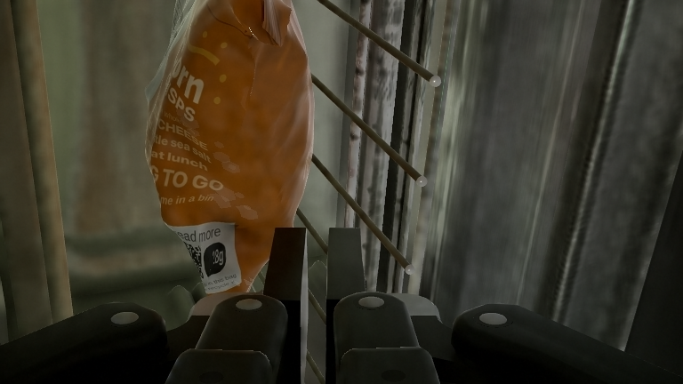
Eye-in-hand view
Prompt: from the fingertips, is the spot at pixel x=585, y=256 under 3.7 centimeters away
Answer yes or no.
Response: no

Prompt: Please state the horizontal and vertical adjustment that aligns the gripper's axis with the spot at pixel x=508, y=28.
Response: right: 5.8 centimeters, up: 4.3 centimeters

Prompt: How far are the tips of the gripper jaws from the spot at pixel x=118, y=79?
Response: 23.0 centimeters

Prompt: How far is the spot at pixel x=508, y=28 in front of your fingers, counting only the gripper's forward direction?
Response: 9.8 centimeters

